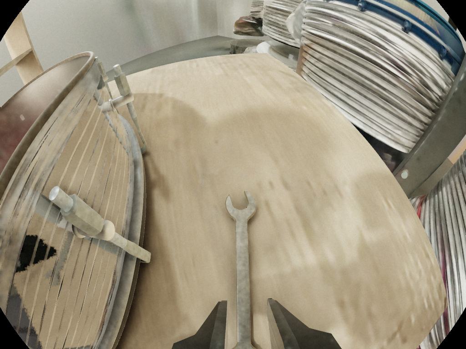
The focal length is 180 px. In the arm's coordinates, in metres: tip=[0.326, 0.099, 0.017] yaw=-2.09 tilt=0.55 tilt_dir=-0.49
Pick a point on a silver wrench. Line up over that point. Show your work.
Silver wrench: pixel (243, 283)
Spot straight below the gripper: (244, 301)
Error right in the image ≈ -0.001 m
Error up in the image ≈ 0.010 m
Image right, in the arm's axes = (cos(yaw), sin(yaw)) = (cos(-2.09), sin(-2.09)) = (-0.496, -0.868)
Image up, in the arm's axes = (-sin(yaw), cos(yaw)) = (0.868, -0.496)
Move = error right × image right + error up × image up = -0.001 × (-0.496, -0.868) + 0.010 × (0.868, -0.496) = (0.009, -0.004) m
Target = tip + move = (0.326, 0.099) + (0.009, -0.004) = (0.335, 0.095) m
Length of the move = √(0.009² + (-0.004)²) = 0.010 m
Already lined up (within 0.02 m)? 0.010 < 0.02, so yes
